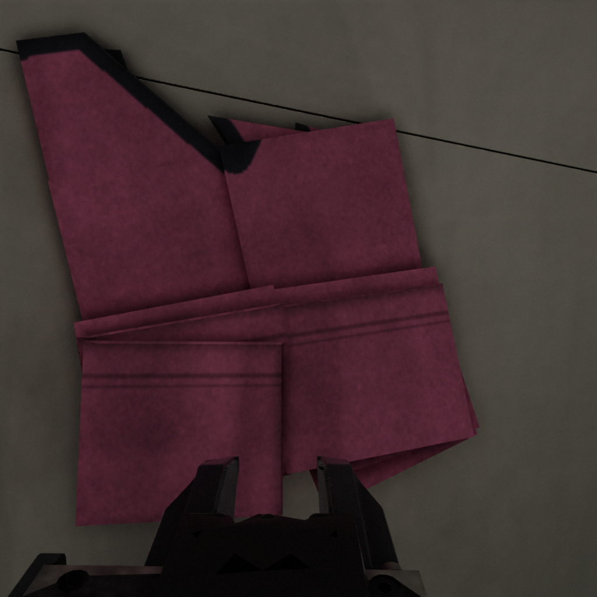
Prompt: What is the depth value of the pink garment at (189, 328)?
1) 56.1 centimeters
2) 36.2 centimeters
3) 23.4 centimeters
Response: 3)

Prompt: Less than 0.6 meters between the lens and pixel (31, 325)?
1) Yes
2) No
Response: 1)

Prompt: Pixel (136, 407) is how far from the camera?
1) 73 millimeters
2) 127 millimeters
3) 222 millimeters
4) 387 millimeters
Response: 3)

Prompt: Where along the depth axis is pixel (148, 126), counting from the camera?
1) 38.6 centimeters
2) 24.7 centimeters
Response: 2)

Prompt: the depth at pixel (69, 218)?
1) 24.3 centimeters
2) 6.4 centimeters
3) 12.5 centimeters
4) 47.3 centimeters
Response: 1)

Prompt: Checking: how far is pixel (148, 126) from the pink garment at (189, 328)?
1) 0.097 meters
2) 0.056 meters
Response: 1)

